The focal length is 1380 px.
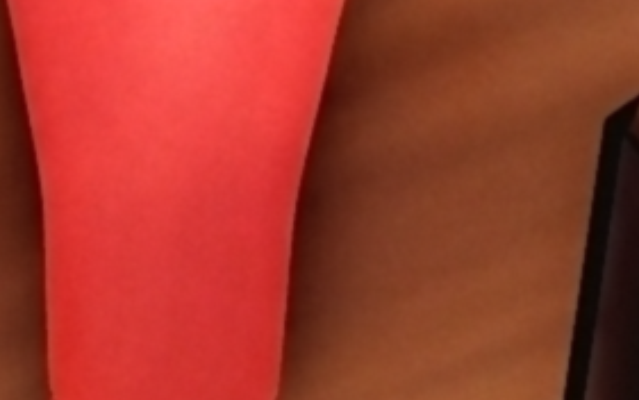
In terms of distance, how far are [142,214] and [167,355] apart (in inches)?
0.46

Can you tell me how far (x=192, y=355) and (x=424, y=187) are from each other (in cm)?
2.7

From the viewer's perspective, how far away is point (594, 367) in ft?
0.290

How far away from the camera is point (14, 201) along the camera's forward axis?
0.374 ft

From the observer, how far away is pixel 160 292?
99mm

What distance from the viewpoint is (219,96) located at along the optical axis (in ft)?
0.301

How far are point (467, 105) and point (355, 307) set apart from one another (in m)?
0.021

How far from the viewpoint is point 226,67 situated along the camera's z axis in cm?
9.1

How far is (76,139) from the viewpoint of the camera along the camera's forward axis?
0.094 m

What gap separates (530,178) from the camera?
11.8 centimetres

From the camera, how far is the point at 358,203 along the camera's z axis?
0.386 feet

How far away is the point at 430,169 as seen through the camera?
4.60 inches

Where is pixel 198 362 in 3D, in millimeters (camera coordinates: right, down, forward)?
(-9, 12, 102)

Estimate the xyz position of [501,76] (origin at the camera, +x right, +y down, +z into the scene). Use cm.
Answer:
(1.5, -1.0, 11.4)

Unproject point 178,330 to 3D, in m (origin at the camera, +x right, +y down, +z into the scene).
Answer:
(-0.010, 0.009, 0.100)
